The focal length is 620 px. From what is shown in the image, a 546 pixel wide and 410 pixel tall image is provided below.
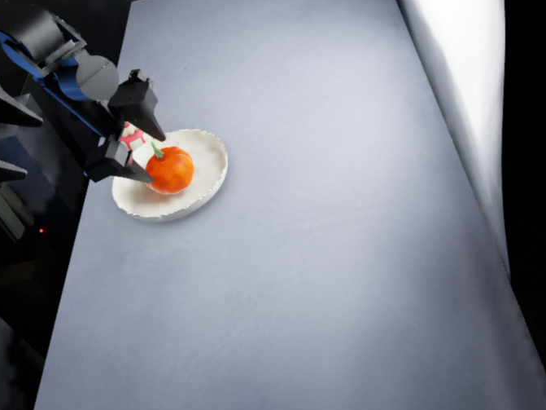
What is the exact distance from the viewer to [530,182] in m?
1.775

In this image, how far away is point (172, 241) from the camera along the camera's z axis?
0.929 metres

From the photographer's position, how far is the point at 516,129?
76.00 inches

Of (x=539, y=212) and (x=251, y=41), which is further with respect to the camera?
(x=539, y=212)

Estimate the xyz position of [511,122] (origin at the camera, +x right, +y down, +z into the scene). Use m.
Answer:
(0.763, -0.263, 1.955)

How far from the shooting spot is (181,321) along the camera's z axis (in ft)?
2.712

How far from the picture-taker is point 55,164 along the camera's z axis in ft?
4.531

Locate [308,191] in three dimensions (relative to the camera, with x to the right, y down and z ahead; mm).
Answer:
(54, -20, 925)

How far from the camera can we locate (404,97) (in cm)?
101.3

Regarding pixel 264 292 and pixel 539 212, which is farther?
pixel 539 212

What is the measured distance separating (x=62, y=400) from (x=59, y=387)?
2.0cm

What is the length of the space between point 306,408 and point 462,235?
11.78 inches

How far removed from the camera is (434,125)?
3.117ft

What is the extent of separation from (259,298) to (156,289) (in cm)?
15.5

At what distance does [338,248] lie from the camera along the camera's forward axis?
84.0 centimetres

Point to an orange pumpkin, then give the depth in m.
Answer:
(180, 172), 0.959 m

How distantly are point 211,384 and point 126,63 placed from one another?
2.625 ft
